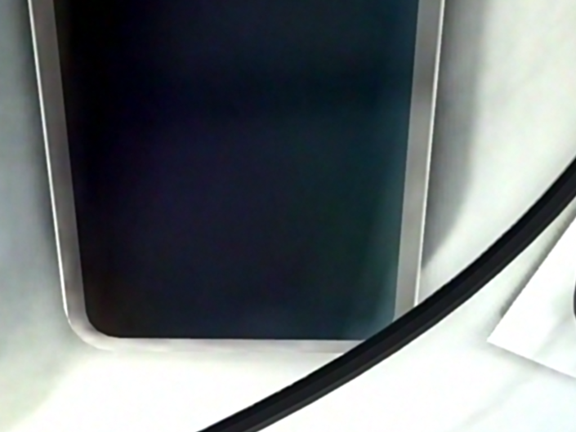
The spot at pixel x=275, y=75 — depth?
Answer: 0.168m.
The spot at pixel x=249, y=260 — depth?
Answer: 0.186m.
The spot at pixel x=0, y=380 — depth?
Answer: 0.220m.
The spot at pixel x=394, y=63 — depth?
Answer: 0.168m.
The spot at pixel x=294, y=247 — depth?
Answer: 0.185m.
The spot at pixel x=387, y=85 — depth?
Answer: 0.170m.
